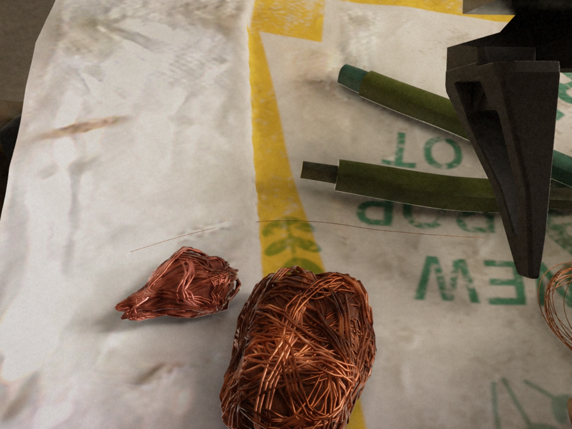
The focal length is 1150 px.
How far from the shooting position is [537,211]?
1.269 ft

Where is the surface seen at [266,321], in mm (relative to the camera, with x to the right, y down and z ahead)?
(-6, 33, 360)

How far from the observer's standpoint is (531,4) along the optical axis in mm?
404

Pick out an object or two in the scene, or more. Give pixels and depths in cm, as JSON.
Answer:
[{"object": "green handled pliers", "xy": [443, 187], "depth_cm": 45.6}, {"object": "loose copper wire ring", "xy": [546, 311], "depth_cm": 41.8}]

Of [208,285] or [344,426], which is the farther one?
[208,285]

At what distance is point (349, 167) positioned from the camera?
45.8 cm

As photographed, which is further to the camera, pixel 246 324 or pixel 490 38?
pixel 490 38

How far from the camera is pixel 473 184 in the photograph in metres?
0.460

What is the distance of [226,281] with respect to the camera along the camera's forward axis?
392 millimetres

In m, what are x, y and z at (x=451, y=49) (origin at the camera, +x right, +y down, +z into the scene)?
(0.061, -0.060, 0.422)

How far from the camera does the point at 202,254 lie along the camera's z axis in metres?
0.405

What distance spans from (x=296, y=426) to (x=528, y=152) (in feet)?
0.396

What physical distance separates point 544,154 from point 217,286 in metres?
0.117

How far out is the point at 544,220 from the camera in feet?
1.275

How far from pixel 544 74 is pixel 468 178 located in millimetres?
101

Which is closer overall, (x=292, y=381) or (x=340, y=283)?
(x=292, y=381)

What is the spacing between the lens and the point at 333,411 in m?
0.336

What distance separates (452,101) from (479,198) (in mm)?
49
